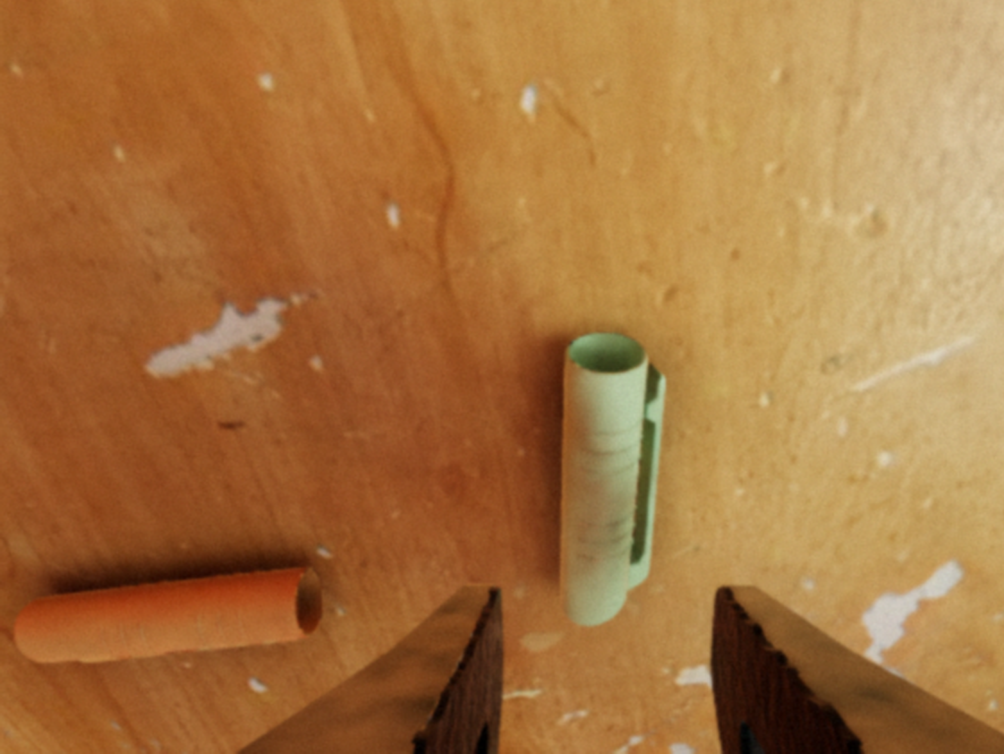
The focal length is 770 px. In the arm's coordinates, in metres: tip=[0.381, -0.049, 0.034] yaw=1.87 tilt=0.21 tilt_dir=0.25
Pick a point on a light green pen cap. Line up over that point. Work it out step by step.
Light green pen cap: pixel (616, 362)
Going straight down, the gripper lands at: (603, 522)
Gap right in the picture ≈ 0.001 m
Gap up in the picture ≈ 0.025 m
Picture right, in the arm's axes = (cos(yaw), sin(yaw)) = (cos(1.87), sin(1.87)) = (-0.295, 0.956)
Picture up, in the arm's axes = (-sin(yaw), cos(yaw)) = (-0.956, -0.295)
Move = gap right · picture right + gap up · picture up = 0.001 · (-0.295, 0.956) + 0.025 · (-0.956, -0.295) = (-0.024, -0.006) m
Target = tip + move = (0.381, -0.049) + (-0.024, -0.006) = (0.357, -0.055) m
Length of the move = √((-0.024)² + (-0.006)²) = 0.025 m
Lined up to begin with (within 0.02 m)? 0.025 ≥ 0.02, so no
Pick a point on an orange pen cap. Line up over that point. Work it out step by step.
Orange pen cap: pixel (136, 633)
Going straight down, the gripper lands at: (603, 522)
Gap right in the picture ≈ -0.088 m
Gap up in the picture ≈ -0.030 m
Picture right, in the arm's axes = (cos(yaw), sin(yaw)) = (cos(1.87), sin(1.87)) = (-0.295, 0.956)
Picture up, in the arm's axes = (-sin(yaw), cos(yaw)) = (-0.956, -0.295)
Move = gap right · picture right + gap up · picture up = -0.088 · (-0.295, 0.956) + (-0.030) · (-0.956, -0.295) = (0.055, -0.075) m
Target = tip + move = (0.381, -0.049) + (0.055, -0.075) = (0.436, -0.124) m
Length of the move = √(0.055² + (-0.075)²) = 0.093 m
Lined up to begin with (within 0.02 m)? 0.093 ≥ 0.02, so no
